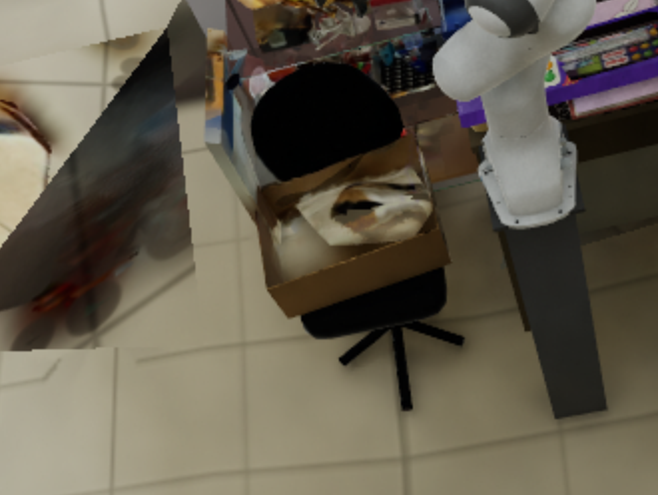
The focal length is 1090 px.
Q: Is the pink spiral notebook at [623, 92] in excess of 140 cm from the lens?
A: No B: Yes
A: B: Yes
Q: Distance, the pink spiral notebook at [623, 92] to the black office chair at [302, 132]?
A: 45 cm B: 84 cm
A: B: 84 cm
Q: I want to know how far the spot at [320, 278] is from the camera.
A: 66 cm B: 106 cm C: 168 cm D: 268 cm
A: D: 268 cm
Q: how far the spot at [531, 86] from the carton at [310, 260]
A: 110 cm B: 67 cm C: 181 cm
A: A: 110 cm
